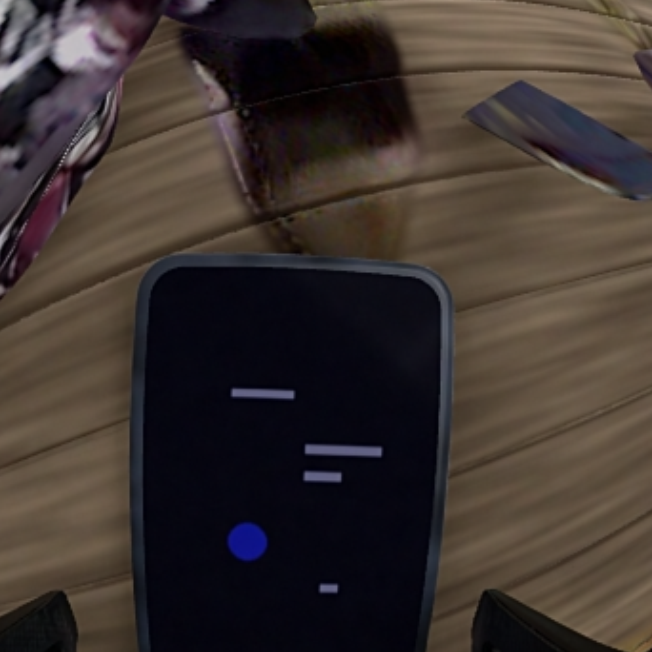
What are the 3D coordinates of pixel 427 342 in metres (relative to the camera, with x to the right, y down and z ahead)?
(0.025, 0.003, 0.110)

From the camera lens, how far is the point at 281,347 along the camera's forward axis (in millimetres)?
107

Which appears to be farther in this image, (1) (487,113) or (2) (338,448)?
(1) (487,113)

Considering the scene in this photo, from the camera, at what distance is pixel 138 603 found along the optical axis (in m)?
0.092

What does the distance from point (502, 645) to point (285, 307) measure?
89mm

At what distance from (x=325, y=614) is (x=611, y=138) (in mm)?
153

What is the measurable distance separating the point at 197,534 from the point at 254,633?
0.100 feet

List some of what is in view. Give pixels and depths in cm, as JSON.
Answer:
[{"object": "smartphone", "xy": [328, 439], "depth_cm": 10.4}]

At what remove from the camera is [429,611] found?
9.9 centimetres

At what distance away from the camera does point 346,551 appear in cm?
9.9

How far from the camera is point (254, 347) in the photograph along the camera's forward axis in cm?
10.6

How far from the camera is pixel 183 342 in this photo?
10.5cm

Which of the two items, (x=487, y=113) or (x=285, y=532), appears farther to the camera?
(x=487, y=113)

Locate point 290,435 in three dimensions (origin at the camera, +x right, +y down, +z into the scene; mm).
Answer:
(-8, 26, 103)

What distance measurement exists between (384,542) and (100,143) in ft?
0.454

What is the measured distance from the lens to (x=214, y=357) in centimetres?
10.5

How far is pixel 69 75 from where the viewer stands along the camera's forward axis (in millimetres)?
87
